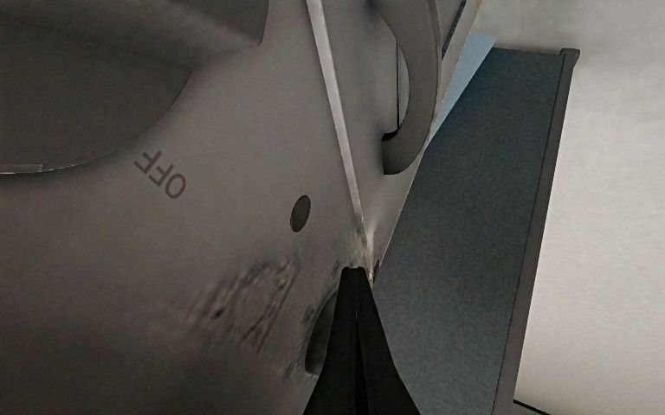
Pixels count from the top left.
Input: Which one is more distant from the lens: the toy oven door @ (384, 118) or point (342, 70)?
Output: the toy oven door @ (384, 118)
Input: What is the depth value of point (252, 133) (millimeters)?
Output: roughly 82 millimeters
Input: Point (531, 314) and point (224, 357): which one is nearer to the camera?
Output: point (224, 357)
